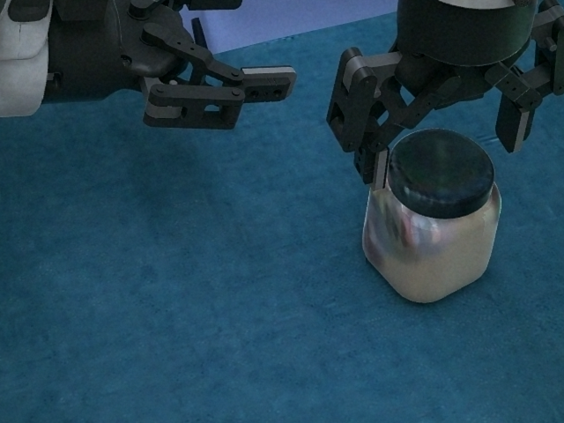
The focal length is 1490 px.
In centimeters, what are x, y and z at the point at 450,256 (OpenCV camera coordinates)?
(10.7, 2.9, 94.3)

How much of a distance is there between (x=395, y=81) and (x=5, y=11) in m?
0.226

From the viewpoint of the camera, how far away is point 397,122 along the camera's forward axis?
0.850 m

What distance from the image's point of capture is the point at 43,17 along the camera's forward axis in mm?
849

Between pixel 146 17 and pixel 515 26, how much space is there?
25.4 cm

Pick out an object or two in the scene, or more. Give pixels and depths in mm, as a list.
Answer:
- jar (457, 250): 943 mm

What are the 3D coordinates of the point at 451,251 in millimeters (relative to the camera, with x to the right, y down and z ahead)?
(107, 25, 939)

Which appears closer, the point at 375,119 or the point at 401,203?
the point at 375,119

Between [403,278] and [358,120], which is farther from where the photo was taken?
[403,278]

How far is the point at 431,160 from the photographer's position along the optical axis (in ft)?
3.063

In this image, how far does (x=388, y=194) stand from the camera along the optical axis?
36.93 inches

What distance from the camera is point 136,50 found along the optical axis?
2.985ft

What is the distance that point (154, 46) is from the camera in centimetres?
91.6

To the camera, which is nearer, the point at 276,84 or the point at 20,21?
the point at 20,21

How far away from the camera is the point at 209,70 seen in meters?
0.914

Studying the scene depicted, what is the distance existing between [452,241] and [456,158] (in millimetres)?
53

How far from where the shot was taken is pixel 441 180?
0.923 meters

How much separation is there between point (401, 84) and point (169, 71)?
6.40 inches
